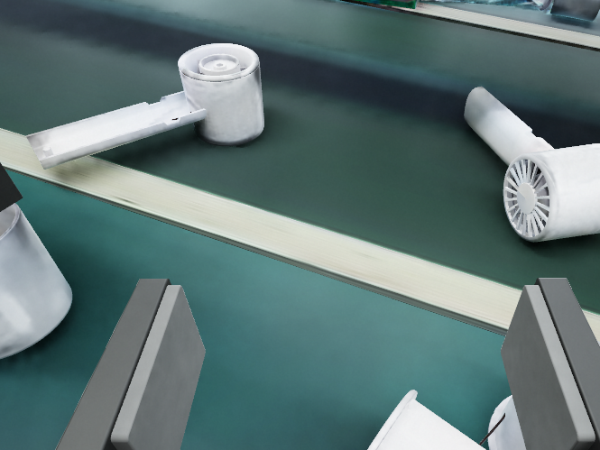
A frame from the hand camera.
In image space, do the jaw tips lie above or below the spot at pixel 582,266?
The jaw tips appear below the spot at pixel 582,266 in the 2D image.
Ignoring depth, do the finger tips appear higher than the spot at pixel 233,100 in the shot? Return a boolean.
False.
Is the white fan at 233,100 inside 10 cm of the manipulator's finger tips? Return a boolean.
false
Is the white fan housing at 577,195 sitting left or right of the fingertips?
Right, I think.
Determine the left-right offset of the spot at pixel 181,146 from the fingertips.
Estimate: 13.1 cm to the left.
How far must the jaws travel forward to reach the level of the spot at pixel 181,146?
Something like 24.5 cm.
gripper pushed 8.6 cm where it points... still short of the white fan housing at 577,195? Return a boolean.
true
